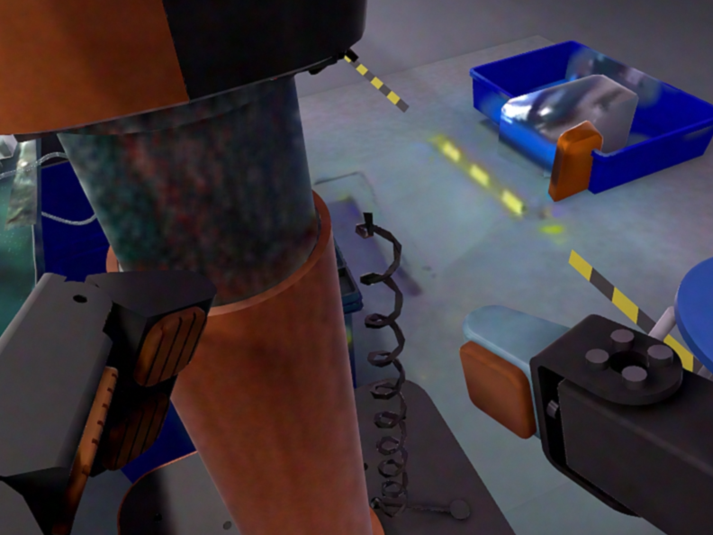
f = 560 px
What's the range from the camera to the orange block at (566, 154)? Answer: 165.8 cm
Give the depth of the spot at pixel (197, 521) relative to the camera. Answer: 82.9 cm
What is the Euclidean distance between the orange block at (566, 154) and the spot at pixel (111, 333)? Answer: 172.3 cm
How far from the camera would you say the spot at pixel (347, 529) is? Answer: 59.8 cm
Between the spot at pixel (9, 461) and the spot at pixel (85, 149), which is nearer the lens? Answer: the spot at pixel (9, 461)
